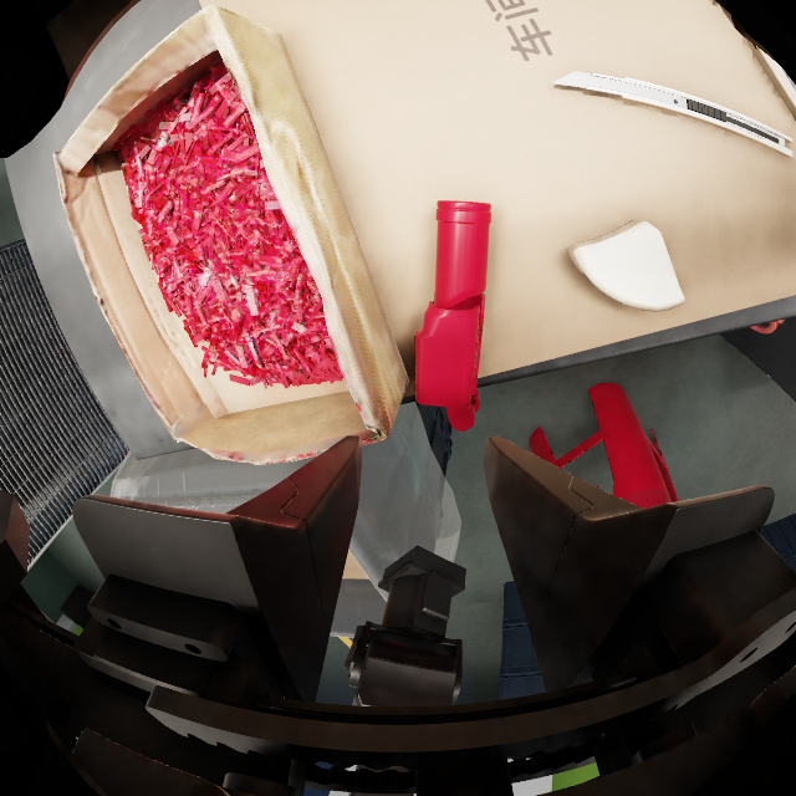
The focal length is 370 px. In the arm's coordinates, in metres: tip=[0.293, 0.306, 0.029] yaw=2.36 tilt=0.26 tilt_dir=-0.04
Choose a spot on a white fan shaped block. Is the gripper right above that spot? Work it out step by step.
White fan shaped block: pixel (649, 280)
Spot straight below the gripper: (446, 342)
Gap right in the picture: about 0.104 m
Gap up in the picture: about 0.044 m
Picture right, in the arm's axes = (cos(yaw), sin(yaw)) = (cos(2.36), sin(2.36)) = (-0.710, 0.704)
Picture up, in the arm's axes = (-sin(yaw), cos(yaw)) = (-0.704, -0.710)
Move = gap right * picture right + gap up * picture up = 0.104 * (-0.710, 0.704) + 0.044 * (-0.704, -0.710) = (-0.105, 0.042) m
Target = tip + move = (0.293, 0.306) + (-0.105, 0.042) = (0.188, 0.348) m
Length of the move = sqrt((-0.105)^2 + 0.042^2) = 0.113 m
Lined up (within 0.02 m)? 0.113 >= 0.02, so no
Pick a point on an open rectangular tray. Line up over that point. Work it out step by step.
Open rectangular tray: pixel (193, 409)
Spot straight below the gripper: (446, 342)
Gap right in the picture: about -0.183 m
Gap up in the picture: about -0.069 m
Picture right, in the arm's axes = (cos(yaw), sin(yaw)) = (cos(2.36), sin(2.36)) = (-0.710, 0.704)
Picture up, in the arm's axes = (-sin(yaw), cos(yaw)) = (-0.704, -0.710)
Move = gap right * picture right + gap up * picture up = -0.183 * (-0.710, 0.704) + (-0.069) * (-0.704, -0.710) = (0.179, -0.080) m
Target = tip + move = (0.293, 0.306) + (0.179, -0.080) = (0.472, 0.226) m
Length of the move = sqrt(0.179^2 + (-0.080)^2) = 0.196 m
Lined up before the move (within 0.02 m)? 0.196 >= 0.02, so no
